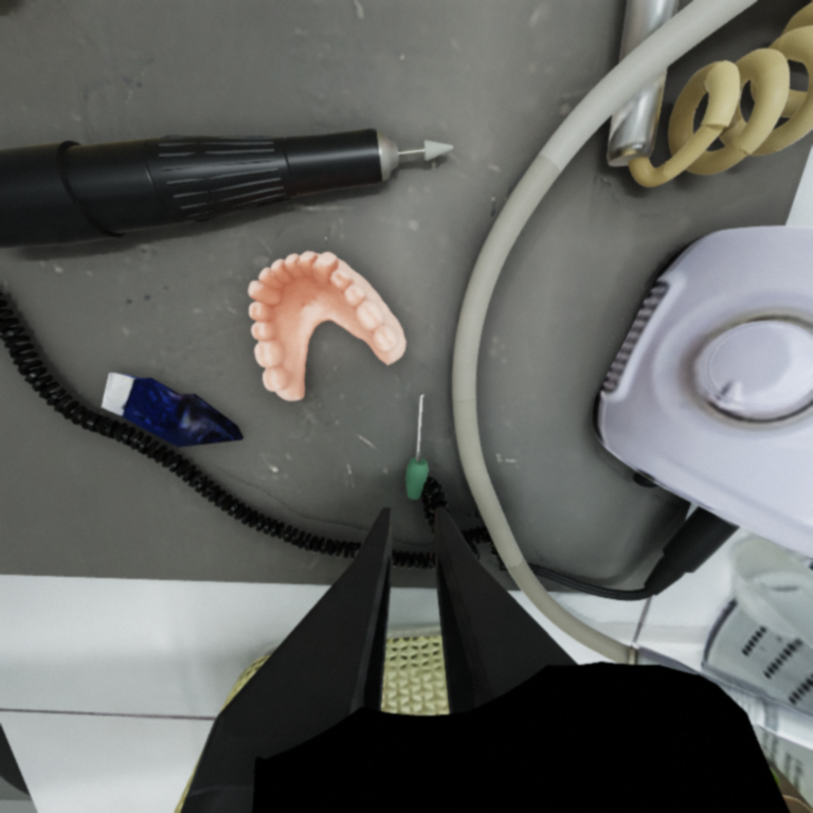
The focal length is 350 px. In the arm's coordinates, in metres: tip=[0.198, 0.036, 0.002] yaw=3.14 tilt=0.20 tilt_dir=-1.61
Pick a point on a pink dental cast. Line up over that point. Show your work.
Pink dental cast: at (327, 296)
Where the gripper would land: (410, 463)
Error right in the image: about -0.034 m
Error up in the image: about 0.076 m
Image right, in the arm's axes = (cos(yaw), sin(yaw)) = (cos(3.14), sin(3.14)) = (-1.000, 0.002)
Image up, in the arm's axes = (-sin(yaw), cos(yaw)) = (-0.002, -1.000)
Move = error right * image right + error up * image up = -0.034 * (-1.000, 0.002) + 0.076 * (-0.002, -1.000) = (0.034, -0.076) m
New position = tip + move = (0.198, 0.036) + (0.034, -0.076) = (0.232, -0.040) m
Distance to move = sqrt(0.034^2 + (-0.076)^2) = 0.083 m
Lined up before the move (within 0.02 m)? 0.083 >= 0.02, so no
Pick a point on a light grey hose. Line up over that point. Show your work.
Light grey hose: at (483, 283)
Where the gripper would land: (410, 463)
Error right in the image: about 0.028 m
Error up in the image: about 0.081 m
Image right, in the arm's axes = (cos(yaw), sin(yaw)) = (cos(3.14), sin(3.14)) = (-1.000, 0.002)
Image up, in the arm's axes = (-sin(yaw), cos(yaw)) = (-0.002, -1.000)
Move = error right * image right + error up * image up = 0.028 * (-1.000, 0.002) + 0.081 * (-0.002, -1.000) = (-0.028, -0.081) m
New position = tip + move = (0.198, 0.036) + (-0.028, -0.081) = (0.170, -0.045) m
Distance to move = sqrt((-0.028)^2 + (-0.081)^2) = 0.086 m
Lined up before the move (within 0.02 m)? 0.086 >= 0.02, so no
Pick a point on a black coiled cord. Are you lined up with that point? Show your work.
Black coiled cord: at (23, 369)
Where the gripper would land: (410, 463)
Error right in the image: about -0.163 m
Error up in the image: about 0.046 m
Image right, in the arm's axes = (cos(yaw), sin(yaw)) = (cos(3.14), sin(3.14)) = (-1.000, 0.002)
Image up, in the arm's axes = (-sin(yaw), cos(yaw)) = (-0.002, -1.000)
Move = error right * image right + error up * image up = -0.163 * (-1.000, 0.002) + 0.046 * (-0.002, -1.000) = (0.163, -0.046) m
New position = tip + move = (0.198, 0.036) + (0.163, -0.046) = (0.361, -0.010) m
Distance to move = sqrt(0.163^2 + (-0.046)^2) = 0.169 m
Lined up (within 0.02 m)? 0.169 >= 0.02, so no
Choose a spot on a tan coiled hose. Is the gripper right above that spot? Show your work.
Tan coiled hose: at (724, 78)
Where the gripper would land: (410, 463)
Error right in the image: about 0.092 m
Error up in the image: about 0.137 m
Image right, in the arm's axes = (cos(yaw), sin(yaw)) = (cos(3.14), sin(3.14)) = (-1.000, 0.002)
Image up, in the arm's axes = (-sin(yaw), cos(yaw)) = (-0.002, -1.000)
Move = error right * image right + error up * image up = 0.092 * (-1.000, 0.002) + 0.137 * (-0.002, -1.000) = (-0.092, -0.137) m
New position = tip + move = (0.198, 0.036) + (-0.092, -0.137) = (0.106, -0.101) m
Distance to move = sqrt((-0.092)^2 + (-0.137)^2) = 0.165 m
Lined up (within 0.02 m)? 0.165 >= 0.02, so no
